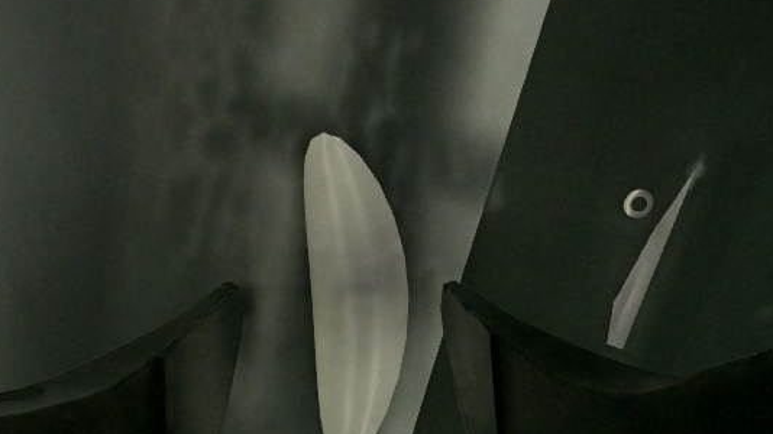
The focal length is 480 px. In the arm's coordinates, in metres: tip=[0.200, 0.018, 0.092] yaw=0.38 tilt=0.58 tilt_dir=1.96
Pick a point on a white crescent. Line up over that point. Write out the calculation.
White crescent: at (365, 264)
Spot straight below the gripper: (341, 266)
Error right in the picture ≈ 0.008 m
Error up in the picture ≈ 0.001 m
Picture right, in the arm's axes = (cos(yaw), sin(yaw)) = (cos(0.38), sin(0.38)) = (0.929, 0.371)
Picture up, in the arm's axes = (-sin(yaw), cos(yaw)) = (-0.371, 0.929)
Move = error right × picture right + error up × picture up = 0.008 × (0.929, 0.371) + 0.001 × (-0.371, 0.929) = (0.007, 0.004) m
Goal = tip + move = (0.200, 0.018) + (0.007, 0.004) = (0.207, 0.022) m
Length of the move = √(0.007² + 0.004²) = 0.008 m
Lined up to begin with (within 0.02 m)? 0.008 < 0.02, so yes
